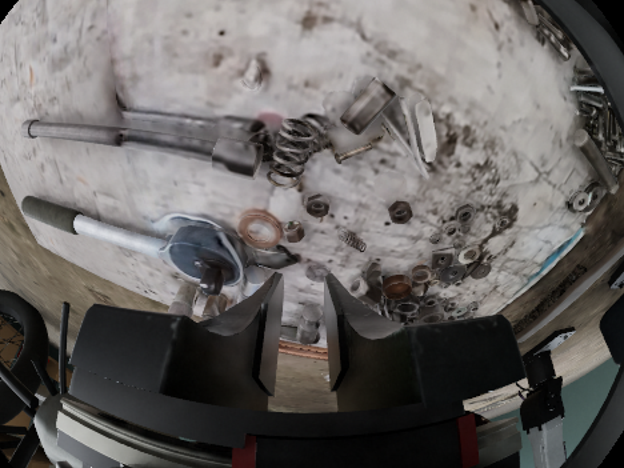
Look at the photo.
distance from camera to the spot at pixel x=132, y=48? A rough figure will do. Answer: around 9 cm
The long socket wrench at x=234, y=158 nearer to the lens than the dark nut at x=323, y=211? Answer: yes
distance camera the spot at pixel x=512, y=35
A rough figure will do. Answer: around 7 cm
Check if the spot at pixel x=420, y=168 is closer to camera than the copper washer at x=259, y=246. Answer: yes
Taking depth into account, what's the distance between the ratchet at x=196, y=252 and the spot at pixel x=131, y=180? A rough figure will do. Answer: around 7 cm
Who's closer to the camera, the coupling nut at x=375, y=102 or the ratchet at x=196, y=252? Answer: the coupling nut
